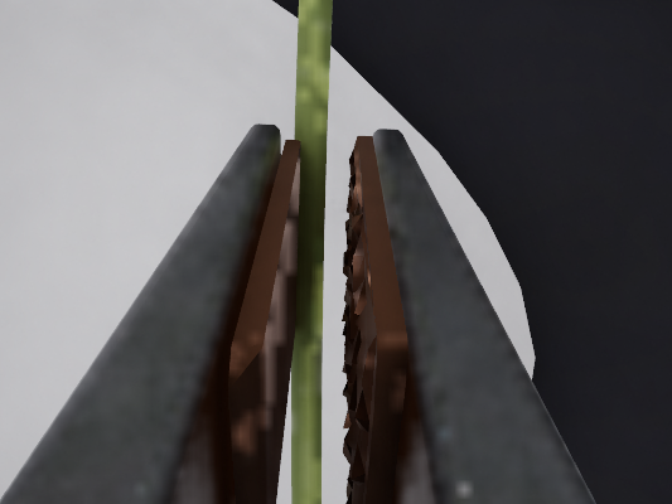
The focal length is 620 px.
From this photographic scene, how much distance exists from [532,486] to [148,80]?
175 millimetres

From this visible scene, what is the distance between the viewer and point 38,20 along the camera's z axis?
179 mm

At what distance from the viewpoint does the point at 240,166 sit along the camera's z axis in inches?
2.58

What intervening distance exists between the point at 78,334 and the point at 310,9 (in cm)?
13.8

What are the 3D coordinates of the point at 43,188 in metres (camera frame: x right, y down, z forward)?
(-0.085, -0.019, 0.181)

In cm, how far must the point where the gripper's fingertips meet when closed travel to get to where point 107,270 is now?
11.5

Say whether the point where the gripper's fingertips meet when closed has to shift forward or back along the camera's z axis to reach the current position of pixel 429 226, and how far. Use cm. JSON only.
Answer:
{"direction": "back", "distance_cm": 3.4}

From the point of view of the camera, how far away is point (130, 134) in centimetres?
18.0

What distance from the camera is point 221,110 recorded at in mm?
180

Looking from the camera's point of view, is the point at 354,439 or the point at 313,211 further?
the point at 313,211

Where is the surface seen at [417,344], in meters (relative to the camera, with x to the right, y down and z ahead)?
(0.005, 0.006, 0.039)

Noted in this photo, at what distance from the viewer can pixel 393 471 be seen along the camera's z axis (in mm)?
44

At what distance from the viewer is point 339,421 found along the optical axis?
0.18 m

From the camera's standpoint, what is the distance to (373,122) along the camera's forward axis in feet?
0.56

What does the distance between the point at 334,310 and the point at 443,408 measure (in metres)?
0.15

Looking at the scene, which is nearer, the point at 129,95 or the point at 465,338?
the point at 465,338

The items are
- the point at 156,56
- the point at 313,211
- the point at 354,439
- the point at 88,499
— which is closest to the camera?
the point at 88,499

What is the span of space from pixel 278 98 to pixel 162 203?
0.05 m

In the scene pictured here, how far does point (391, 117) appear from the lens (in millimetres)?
170

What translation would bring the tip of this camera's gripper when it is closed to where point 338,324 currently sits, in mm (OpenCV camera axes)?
(2, 25, 95)

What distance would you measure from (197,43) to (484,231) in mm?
95

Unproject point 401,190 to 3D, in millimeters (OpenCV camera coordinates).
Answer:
(6, -6, 61)

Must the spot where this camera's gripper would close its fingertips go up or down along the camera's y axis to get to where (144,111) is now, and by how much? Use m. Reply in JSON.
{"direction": "up", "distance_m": 0.037}

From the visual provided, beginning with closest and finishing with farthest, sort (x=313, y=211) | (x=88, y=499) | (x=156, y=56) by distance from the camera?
1. (x=88, y=499)
2. (x=313, y=211)
3. (x=156, y=56)

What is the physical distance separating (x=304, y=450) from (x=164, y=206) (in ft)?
0.37

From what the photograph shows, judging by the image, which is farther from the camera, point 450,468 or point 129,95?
point 129,95

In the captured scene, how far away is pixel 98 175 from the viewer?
0.593 ft
